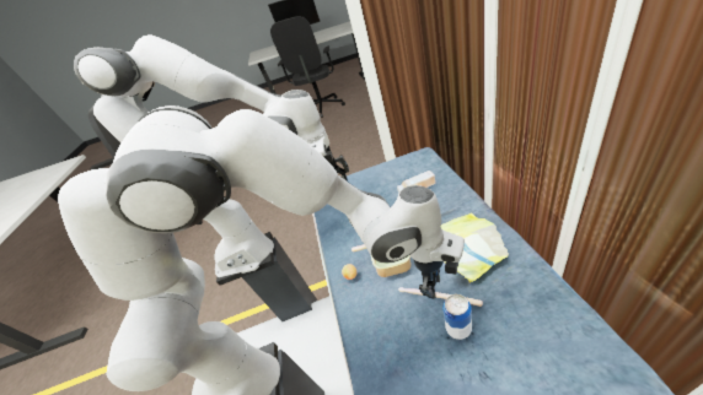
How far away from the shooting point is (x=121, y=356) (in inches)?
19.34

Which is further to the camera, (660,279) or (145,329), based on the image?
(660,279)

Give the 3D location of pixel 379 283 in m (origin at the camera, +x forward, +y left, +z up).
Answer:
(0.922, -0.096, -0.275)

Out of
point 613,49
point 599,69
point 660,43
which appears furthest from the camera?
point 599,69

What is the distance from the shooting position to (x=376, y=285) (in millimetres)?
921

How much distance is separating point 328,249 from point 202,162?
0.771 meters

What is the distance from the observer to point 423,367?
0.687 metres

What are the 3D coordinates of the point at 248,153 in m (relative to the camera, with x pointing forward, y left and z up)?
(0.417, 0.126, 0.053)

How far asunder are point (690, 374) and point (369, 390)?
985 millimetres

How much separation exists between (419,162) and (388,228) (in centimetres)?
85.4

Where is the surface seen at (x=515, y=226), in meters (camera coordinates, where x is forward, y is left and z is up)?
(1.401, -0.827, -0.147)

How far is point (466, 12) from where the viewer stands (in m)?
1.146

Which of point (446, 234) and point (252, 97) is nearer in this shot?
point (446, 234)

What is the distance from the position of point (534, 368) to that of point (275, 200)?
66.0 centimetres

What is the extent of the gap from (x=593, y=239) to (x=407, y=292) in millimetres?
669

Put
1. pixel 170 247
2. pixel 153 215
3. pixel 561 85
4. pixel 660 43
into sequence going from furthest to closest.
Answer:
pixel 561 85
pixel 660 43
pixel 170 247
pixel 153 215

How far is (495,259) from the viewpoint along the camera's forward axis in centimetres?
82.6

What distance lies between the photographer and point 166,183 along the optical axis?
35.6 centimetres

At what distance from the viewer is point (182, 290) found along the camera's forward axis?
0.589 metres

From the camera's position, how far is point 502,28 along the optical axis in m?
1.072

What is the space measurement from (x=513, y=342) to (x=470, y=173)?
1.061 meters

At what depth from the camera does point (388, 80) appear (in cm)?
153.8
